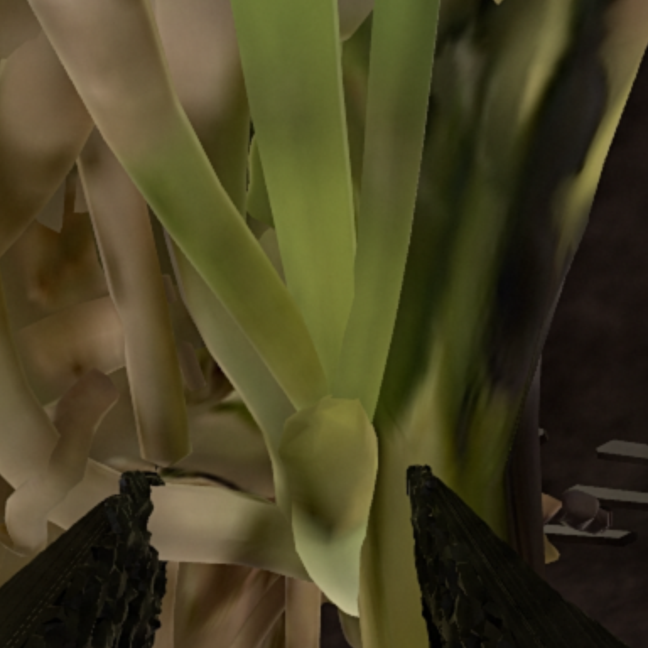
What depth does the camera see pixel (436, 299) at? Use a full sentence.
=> The camera sees pixel (436, 299) at a depth of 9.6 centimeters.
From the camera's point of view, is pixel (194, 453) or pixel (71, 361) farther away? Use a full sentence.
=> For pixel (71, 361) versus pixel (194, 453), the deeper object is pixel (194, 453).
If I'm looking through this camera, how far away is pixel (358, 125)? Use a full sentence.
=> The image puts pixel (358, 125) at a depth of 8.9 centimeters.
